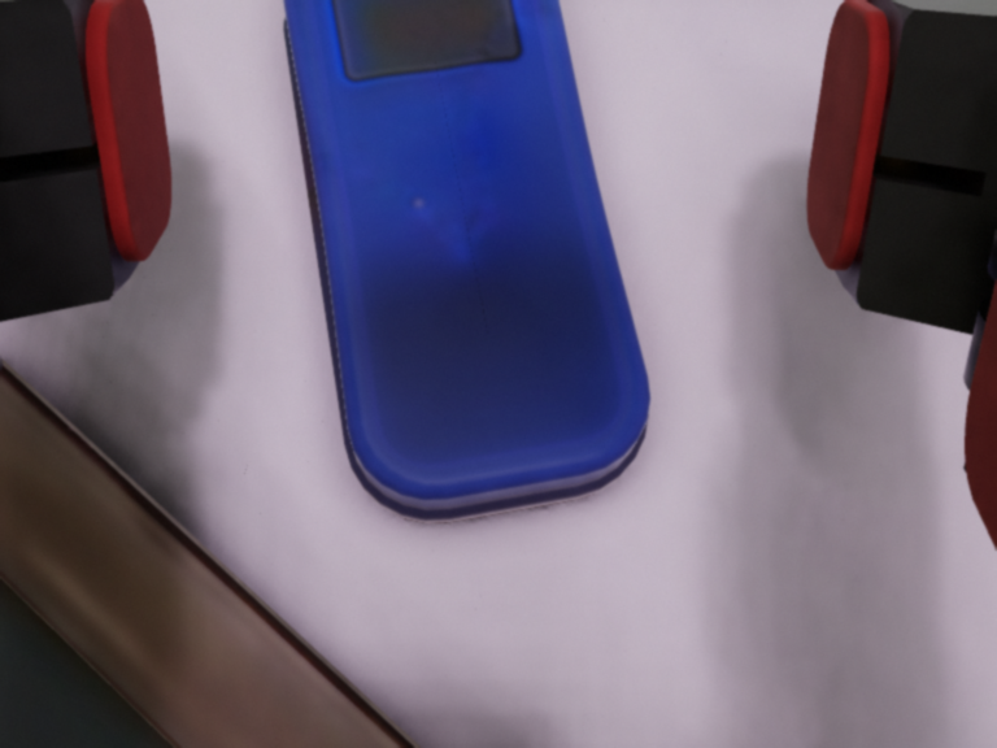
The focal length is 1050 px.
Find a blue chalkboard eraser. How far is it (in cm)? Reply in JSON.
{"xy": [516, 388], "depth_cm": 18.1}
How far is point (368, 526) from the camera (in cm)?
19.4
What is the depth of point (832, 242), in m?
0.143
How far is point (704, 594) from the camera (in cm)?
19.3
